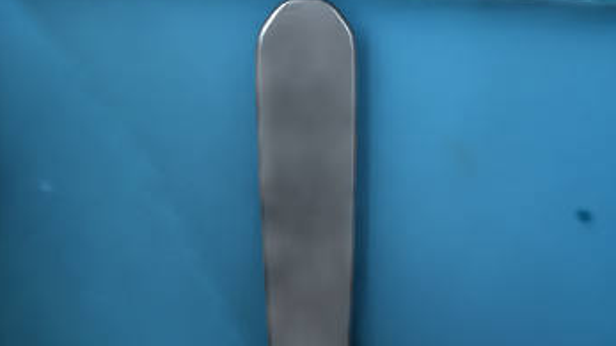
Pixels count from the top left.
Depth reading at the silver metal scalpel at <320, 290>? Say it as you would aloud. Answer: One hundred one millimetres.
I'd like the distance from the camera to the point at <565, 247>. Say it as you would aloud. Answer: One hundred two millimetres.
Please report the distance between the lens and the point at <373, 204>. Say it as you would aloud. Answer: Ninety-nine millimetres.
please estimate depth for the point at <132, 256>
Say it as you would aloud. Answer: One hundred one millimetres.
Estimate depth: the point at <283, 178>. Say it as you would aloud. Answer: Ninety-six millimetres.
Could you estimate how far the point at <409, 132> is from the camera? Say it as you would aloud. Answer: Ninety-six millimetres.
